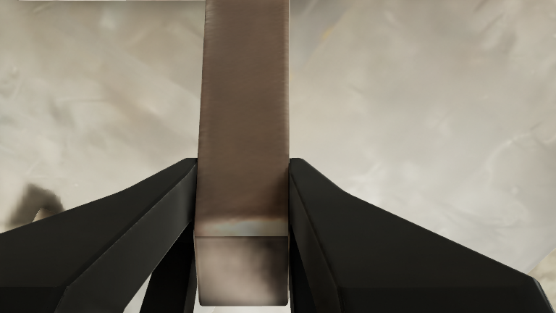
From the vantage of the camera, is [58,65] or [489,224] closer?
[58,65]

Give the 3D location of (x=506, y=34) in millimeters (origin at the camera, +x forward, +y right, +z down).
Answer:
(306, 107, -57)

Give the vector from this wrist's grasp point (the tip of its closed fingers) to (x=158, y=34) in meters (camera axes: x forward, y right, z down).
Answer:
(0.169, -0.049, -0.063)

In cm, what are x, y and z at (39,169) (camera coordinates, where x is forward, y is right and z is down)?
(33.9, -12.4, 0.7)

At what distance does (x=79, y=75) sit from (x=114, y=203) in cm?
24.0

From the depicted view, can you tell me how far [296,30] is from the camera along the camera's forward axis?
0.303m

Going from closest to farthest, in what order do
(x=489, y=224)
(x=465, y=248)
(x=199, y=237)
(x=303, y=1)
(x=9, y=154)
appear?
(x=465, y=248)
(x=199, y=237)
(x=303, y=1)
(x=9, y=154)
(x=489, y=224)

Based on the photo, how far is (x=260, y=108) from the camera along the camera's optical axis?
0.460ft

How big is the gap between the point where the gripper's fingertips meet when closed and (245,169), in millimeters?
13

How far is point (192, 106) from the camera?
322 millimetres

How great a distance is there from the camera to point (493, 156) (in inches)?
13.34

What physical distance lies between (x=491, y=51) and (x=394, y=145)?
66mm

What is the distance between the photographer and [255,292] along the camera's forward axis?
0.114m

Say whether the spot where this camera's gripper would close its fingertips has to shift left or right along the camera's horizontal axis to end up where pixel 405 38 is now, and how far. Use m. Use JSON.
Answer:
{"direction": "right", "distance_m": 0.066}

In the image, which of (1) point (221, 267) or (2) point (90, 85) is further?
(2) point (90, 85)

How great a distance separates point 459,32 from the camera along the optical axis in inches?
12.01

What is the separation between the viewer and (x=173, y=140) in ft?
1.088

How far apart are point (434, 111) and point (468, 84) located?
0.069 feet

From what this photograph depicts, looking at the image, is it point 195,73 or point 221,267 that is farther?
point 195,73

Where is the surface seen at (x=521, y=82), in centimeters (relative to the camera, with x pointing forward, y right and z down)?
(31.8, 11.9, -3.6)

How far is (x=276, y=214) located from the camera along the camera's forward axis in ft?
0.367

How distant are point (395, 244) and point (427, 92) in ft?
0.854

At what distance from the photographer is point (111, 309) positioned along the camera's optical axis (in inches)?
2.84

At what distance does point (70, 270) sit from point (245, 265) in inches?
2.02

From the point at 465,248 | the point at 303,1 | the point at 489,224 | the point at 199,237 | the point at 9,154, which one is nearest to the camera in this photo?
the point at 465,248

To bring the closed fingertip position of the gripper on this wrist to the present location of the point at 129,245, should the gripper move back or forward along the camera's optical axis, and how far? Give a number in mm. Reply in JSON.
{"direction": "back", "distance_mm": 56}

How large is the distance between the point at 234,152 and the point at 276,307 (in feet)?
0.911
